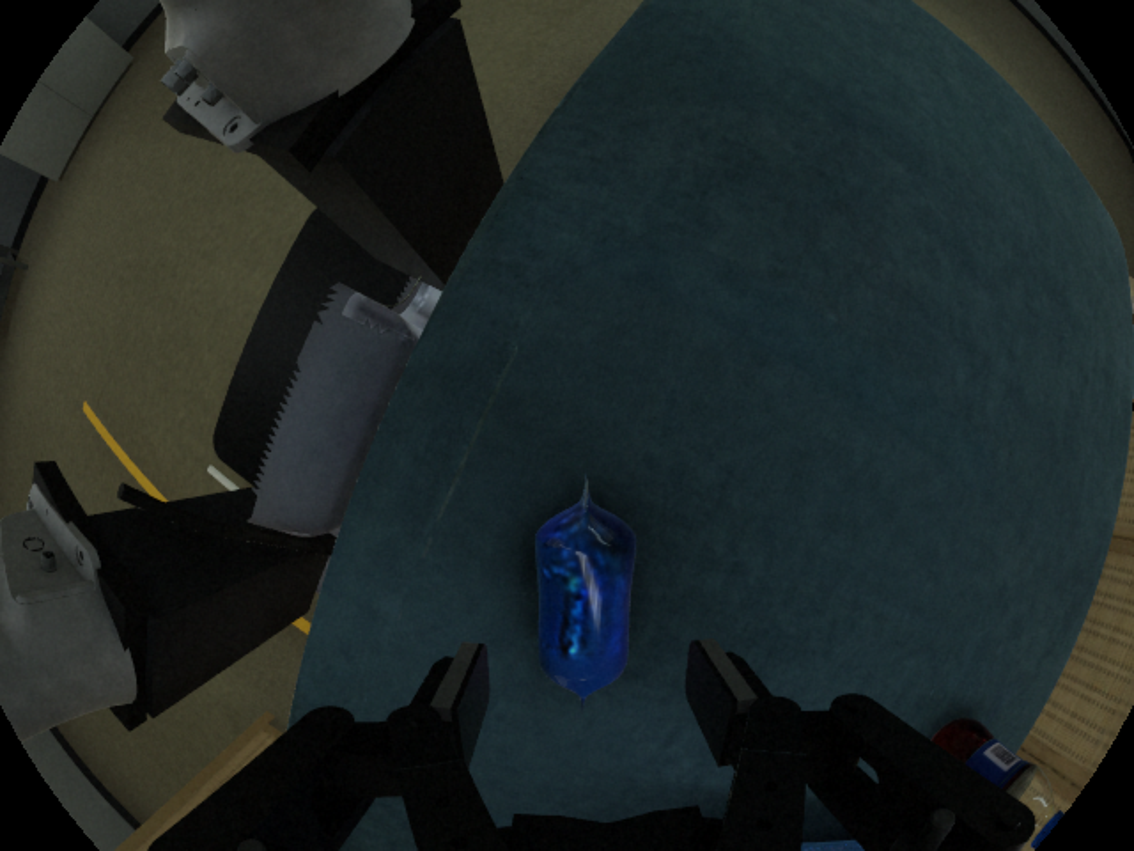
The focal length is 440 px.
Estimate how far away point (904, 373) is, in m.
0.200
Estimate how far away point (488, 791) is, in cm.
19.9
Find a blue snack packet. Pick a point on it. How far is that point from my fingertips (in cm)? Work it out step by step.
Where the fingertips would meet: at (589, 673), depth ≈ 11.6 cm
Blue snack packet: at (571, 541), depth ≈ 16.1 cm
Ahead = object depth - fingertip depth = 16.1 - 11.6 = 4.5 cm
Right of the fingertips ≈ -0.5 cm
Down from the fingertips ≈ -3.1 cm
Straight-line distance = √(ahead² + right² + down²) = √(4.5² + (-0.5)² + (-3.1)²) = 5.5 cm
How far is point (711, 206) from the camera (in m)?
0.202
